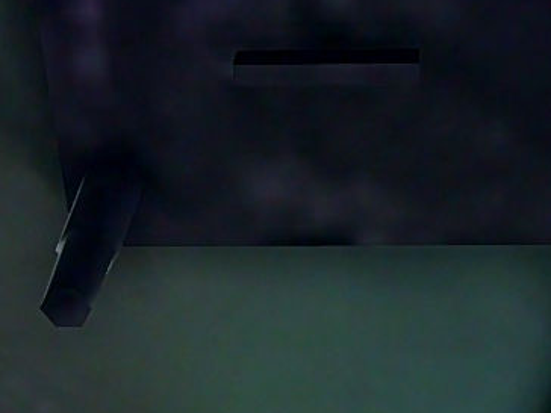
How far away from the viewer does the spot at pixel (470, 220) sit? around 93 mm
Looking at this photo, what's the depth of the spot at pixel (323, 124)? around 90 mm
Where along the depth axis is the spot at pixel (351, 398), counting from the camera? around 106 mm
What is the depth value of the spot at pixel (165, 194)? around 94 mm
Any idea how far the spot at pixel (323, 124) is from the spot at pixel (351, 398)? around 27 mm
From where this photo was taken, how far away is the spot at pixel (17, 144)? around 97 mm
